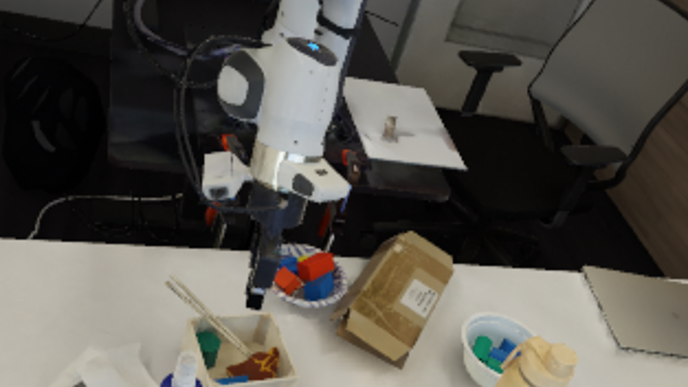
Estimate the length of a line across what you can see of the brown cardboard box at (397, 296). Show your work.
Physical size ~ 14.4 cm
Endpoints: (358, 274), (430, 314)
Size in pixels = sqrt((430 - 358)**2 + (314 - 274)**2) = 82 px
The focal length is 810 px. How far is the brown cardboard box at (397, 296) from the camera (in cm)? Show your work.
Distance = focal length * physical size / size in pixels = 810 * 14.4 / 82 = 142.2 cm
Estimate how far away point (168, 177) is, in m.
2.77
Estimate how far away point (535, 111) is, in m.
2.78
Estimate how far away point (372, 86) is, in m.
1.71
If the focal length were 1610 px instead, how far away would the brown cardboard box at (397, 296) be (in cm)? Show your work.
Distance = focal length * physical size / size in pixels = 1610 * 14.4 / 82 = 282.7 cm
